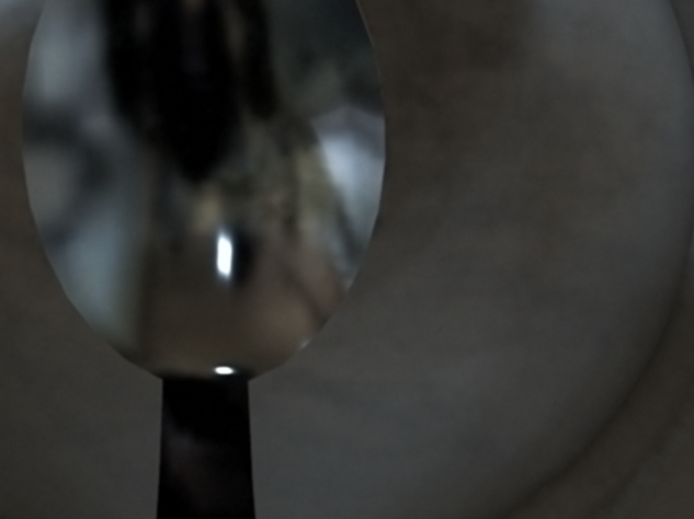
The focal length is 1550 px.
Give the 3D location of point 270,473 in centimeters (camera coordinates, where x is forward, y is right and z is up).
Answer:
(33.7, -1.7, -4.6)

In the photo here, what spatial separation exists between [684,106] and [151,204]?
0.633ft

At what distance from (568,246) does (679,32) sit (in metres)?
0.049

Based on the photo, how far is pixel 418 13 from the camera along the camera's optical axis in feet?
0.993

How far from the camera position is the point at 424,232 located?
1.045 ft

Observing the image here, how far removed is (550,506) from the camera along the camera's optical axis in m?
0.338

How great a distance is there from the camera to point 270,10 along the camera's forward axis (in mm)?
132

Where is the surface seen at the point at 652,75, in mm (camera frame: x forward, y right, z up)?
(309, 60, 37)

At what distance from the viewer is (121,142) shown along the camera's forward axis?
0.449 ft

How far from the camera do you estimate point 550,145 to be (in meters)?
0.313

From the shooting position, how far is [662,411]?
328mm

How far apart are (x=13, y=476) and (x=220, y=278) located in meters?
0.208

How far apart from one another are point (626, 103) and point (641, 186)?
0.018 metres

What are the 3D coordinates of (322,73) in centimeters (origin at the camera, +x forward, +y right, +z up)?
(13.3, -0.2, 1.6)

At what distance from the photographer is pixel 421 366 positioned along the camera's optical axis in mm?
329

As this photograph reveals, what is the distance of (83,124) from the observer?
0.441ft

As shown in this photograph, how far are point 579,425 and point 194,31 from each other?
8.57 inches
